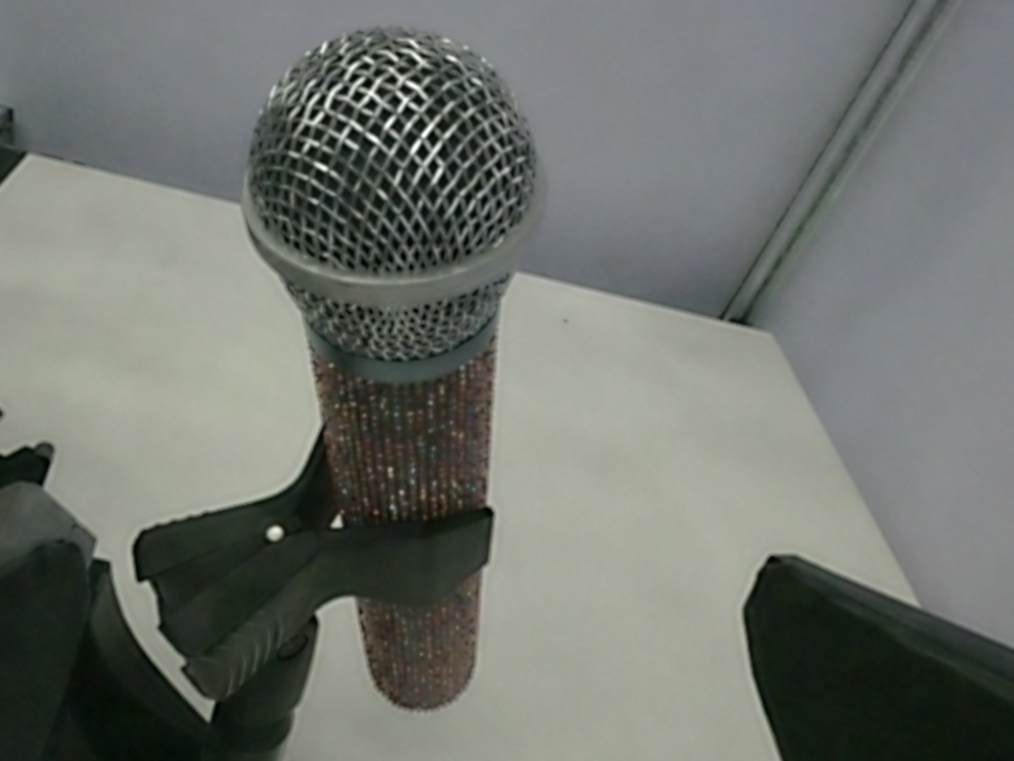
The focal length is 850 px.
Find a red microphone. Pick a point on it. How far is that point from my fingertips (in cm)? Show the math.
Where the fingertips would meet: pixel (412, 539), depth ≈ 10.8 cm
Red microphone: pixel (424, 144), depth ≈ 12.1 cm
Ahead = object depth − fingertip depth = 12.1 − 10.8 = 1.3 cm
Right of the fingertips ≈ 0.2 cm
Down from the fingertips ≈ -5.3 cm
Total distance = √(ahead² + right² + down²) = √(1.3² + 0.2² + (-5.3)²) = 5.5 cm
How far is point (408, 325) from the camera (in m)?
0.138
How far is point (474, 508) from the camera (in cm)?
20.4
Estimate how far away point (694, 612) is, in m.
0.518
